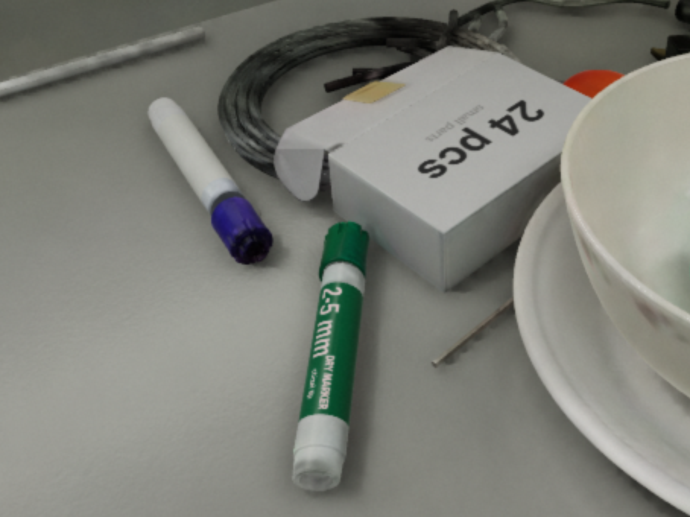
Estimate the real-world distance between the white box at pixel (459, 139) and the green marker at pixel (327, 344). -> 11.9 centimeters
Identify whichever of the coiled black cable at pixel (312, 43) and the surface at (570, 280) lies farther from the camera. -> the coiled black cable at pixel (312, 43)
Determine whether the green marker at pixel (327, 344) or the white box at pixel (459, 139) is closer to the camera. -> the green marker
Find the distance between the surface at (239, 139) and the camera. -> 46.0 centimeters
With the surface at (629, 329) as zero, what's the depth of the surface at (675, 111)? -> 7.9 centimeters
Please report the distance between the lens and the surface at (651, 309). -> 26.7 centimeters
